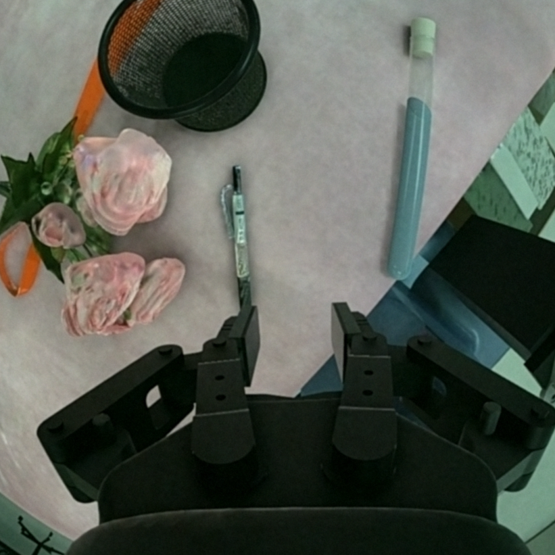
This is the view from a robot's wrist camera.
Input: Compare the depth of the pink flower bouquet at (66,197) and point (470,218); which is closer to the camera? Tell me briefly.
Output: the pink flower bouquet at (66,197)
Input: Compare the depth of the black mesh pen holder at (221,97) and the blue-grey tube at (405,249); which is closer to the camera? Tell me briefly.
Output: the black mesh pen holder
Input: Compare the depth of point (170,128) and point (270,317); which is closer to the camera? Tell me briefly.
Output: point (170,128)
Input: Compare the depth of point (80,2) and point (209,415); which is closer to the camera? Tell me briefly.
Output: point (209,415)
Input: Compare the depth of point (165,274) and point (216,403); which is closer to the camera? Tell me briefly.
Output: point (216,403)
